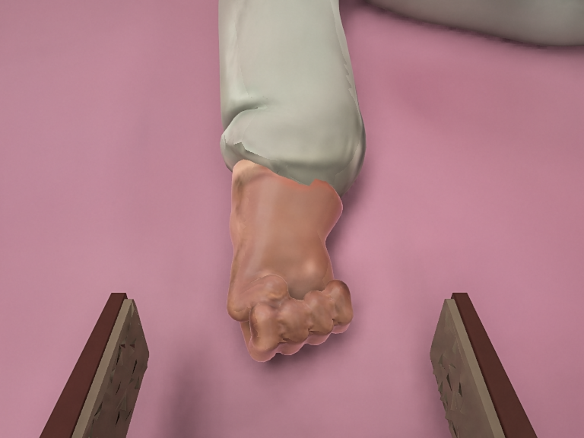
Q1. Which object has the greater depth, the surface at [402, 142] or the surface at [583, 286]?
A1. the surface at [402, 142]

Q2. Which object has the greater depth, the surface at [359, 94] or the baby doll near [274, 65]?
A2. the surface at [359, 94]

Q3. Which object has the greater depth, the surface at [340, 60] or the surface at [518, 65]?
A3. the surface at [518, 65]

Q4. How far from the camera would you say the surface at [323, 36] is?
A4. 0.164 m

